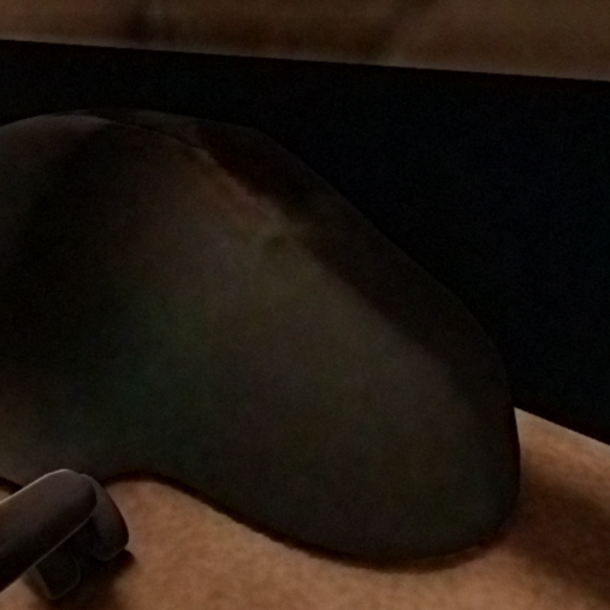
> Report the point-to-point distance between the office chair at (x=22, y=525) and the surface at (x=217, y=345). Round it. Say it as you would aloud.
fourteen centimetres
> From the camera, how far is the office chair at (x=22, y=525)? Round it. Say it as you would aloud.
twenty-nine centimetres
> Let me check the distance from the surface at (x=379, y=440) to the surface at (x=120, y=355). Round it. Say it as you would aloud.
nineteen centimetres
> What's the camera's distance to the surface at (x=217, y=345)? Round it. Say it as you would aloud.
thirty-six centimetres
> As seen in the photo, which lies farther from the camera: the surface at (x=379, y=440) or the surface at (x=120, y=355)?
the surface at (x=120, y=355)
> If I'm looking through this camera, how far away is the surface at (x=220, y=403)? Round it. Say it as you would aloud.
thirty-seven centimetres
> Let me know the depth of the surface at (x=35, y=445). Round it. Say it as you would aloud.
forty-one centimetres
